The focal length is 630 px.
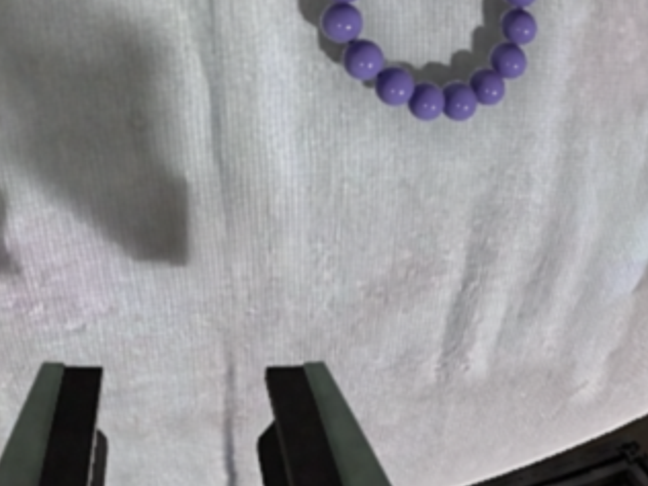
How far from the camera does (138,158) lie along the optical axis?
0.145m

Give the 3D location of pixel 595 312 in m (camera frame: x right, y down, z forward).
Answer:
(0.096, 0.022, 0.208)

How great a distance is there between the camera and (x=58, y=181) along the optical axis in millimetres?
140

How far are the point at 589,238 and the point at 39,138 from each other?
16.2 cm

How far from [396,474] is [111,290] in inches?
5.09

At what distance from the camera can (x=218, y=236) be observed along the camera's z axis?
157 mm

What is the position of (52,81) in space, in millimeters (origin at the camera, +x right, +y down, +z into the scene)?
(-60, -38, 133)

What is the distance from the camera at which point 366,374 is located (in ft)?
0.629

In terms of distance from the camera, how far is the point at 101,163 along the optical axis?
0.467 feet

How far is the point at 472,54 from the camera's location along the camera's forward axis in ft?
0.518

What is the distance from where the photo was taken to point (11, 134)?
133 millimetres

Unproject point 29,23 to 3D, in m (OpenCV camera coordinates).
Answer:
(-0.064, -0.052, 0.127)

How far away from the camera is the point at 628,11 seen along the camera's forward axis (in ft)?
0.537

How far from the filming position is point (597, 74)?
0.168 m
